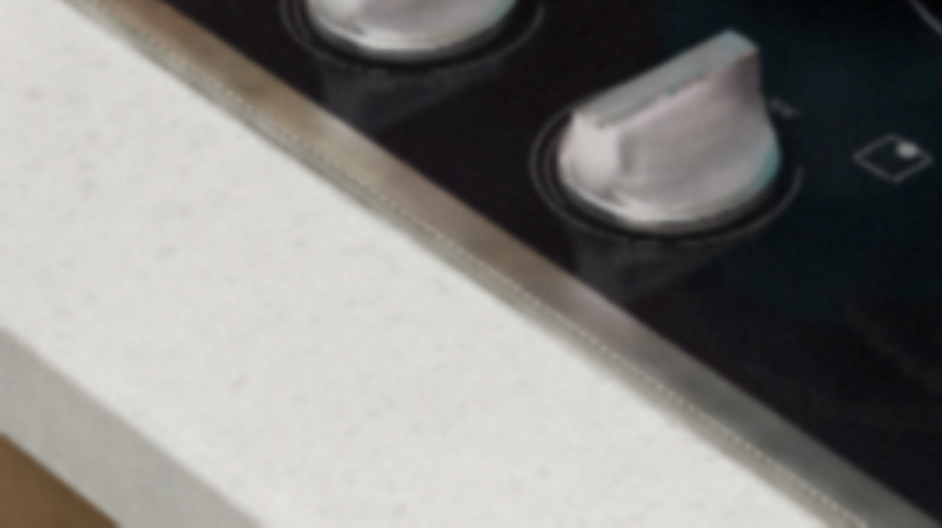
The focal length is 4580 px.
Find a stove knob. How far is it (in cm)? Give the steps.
Location: (653, 148)
Edge pixels: (578, 202), (766, 108)
Span in pixels = √((766 - 578)² + (202 - 108)²) = 210 px
Actual span ≈ 4.1 cm
Distance from the camera = focal length × actual span / span in pixels = 4580 × 4.1 / 210 = 89.4 cm
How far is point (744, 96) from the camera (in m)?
0.852
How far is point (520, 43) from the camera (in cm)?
88.8
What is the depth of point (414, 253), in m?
0.839
